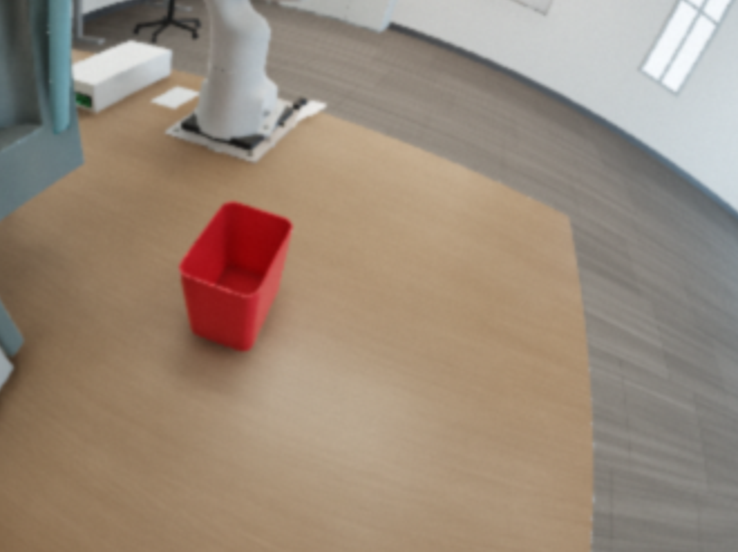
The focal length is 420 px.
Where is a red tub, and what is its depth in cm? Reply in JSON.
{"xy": [244, 269], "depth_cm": 57.7}
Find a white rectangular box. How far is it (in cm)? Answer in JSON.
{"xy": [106, 79], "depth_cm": 69.7}
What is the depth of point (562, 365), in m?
0.643
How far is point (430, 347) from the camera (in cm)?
59.1
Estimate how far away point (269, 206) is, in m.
0.682
